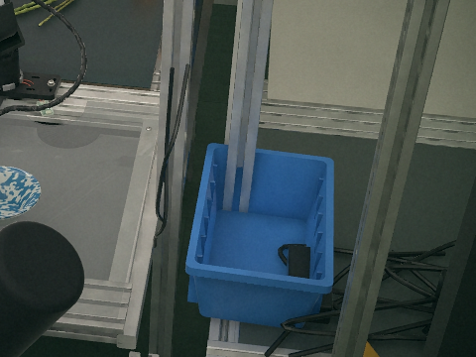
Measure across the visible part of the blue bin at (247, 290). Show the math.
Physical span ≈ 18.5 cm
Edges: (192, 228), (333, 246)
Span in the image = √((333 − 192)² + (246 − 228)²) = 142 px
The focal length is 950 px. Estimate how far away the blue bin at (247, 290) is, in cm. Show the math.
Depth = focal length × physical span ÷ span in the image = 950 × 18.5 ÷ 142 = 123.8 cm
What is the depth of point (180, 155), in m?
1.398
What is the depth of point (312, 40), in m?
1.888
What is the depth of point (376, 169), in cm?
90.5
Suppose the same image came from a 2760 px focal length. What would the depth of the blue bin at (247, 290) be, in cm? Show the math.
Depth = focal length × physical span ÷ span in the image = 2760 × 18.5 ÷ 142 = 359.6 cm
